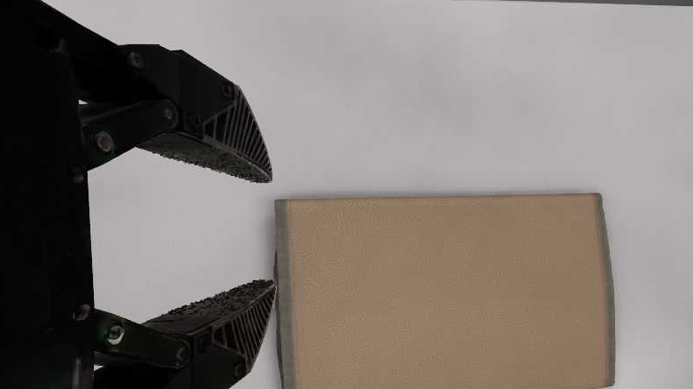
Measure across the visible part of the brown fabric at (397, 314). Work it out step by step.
Real span ≈ 33.8 cm
Edges: (276, 319), (614, 306)
Span in pixels = √((614 − 276)² + (319 − 306)²) = 338 px
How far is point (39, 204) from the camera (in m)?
0.062
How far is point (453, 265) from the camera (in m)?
0.372
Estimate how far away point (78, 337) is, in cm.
6.8
